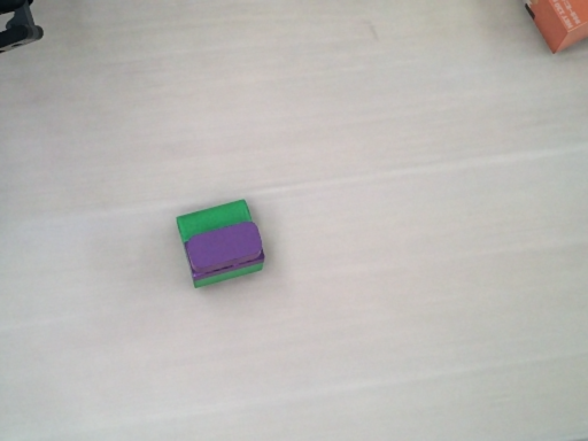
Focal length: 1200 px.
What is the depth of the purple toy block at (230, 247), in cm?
105.4
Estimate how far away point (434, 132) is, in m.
1.111
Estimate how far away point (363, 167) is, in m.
1.099
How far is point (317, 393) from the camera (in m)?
1.050
